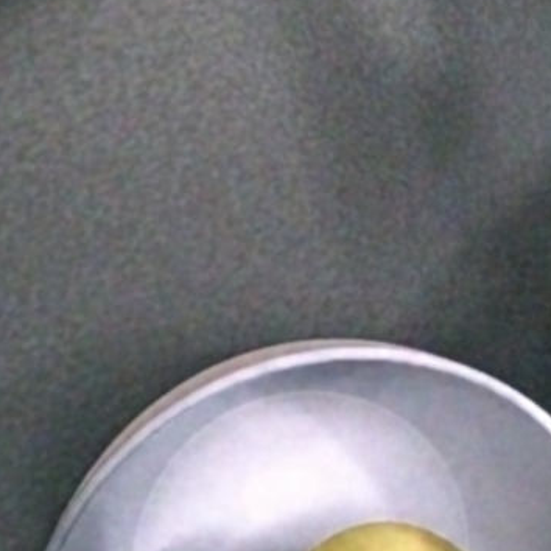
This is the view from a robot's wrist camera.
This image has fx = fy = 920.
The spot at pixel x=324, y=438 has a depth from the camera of 8.6 in.
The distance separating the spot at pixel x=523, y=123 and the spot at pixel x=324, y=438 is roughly 3.6 in.
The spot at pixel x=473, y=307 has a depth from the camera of 8.9 in.
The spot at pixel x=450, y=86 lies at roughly 8.7 in from the camera.
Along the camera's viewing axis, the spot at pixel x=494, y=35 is 8.7 in out.
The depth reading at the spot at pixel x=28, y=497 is 8.4 in.
